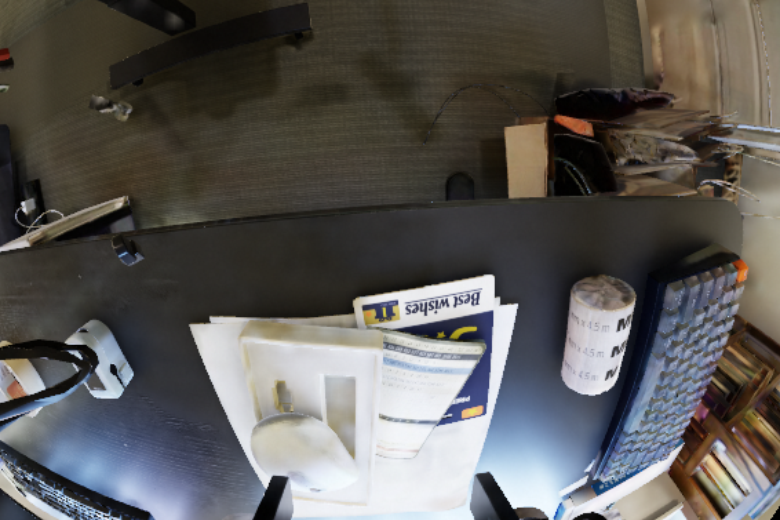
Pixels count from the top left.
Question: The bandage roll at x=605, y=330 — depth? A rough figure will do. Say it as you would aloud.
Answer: seven inches

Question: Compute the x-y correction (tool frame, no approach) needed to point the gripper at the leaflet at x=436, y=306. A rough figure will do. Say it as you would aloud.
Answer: right: one inch; up: three inches

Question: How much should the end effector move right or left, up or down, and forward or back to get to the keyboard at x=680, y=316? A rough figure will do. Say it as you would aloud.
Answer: right: ten inches; up: two inches; forward: three inches

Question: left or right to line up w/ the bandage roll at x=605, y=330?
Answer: right

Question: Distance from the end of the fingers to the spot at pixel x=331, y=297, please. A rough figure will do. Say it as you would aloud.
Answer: five inches

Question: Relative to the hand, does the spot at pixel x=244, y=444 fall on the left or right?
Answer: left

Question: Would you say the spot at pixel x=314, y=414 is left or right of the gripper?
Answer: left

